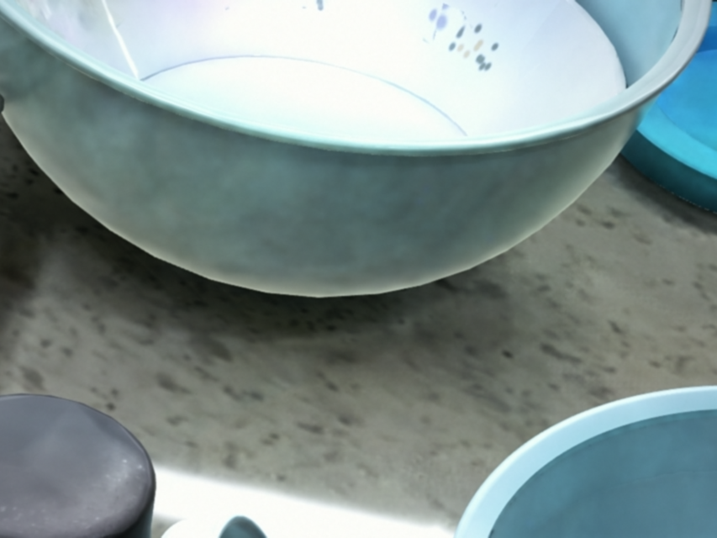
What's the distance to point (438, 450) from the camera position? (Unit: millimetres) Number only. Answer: 867
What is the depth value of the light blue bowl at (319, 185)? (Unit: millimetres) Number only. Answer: 817
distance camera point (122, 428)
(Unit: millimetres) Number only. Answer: 513
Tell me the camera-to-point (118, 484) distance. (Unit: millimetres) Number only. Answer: 502
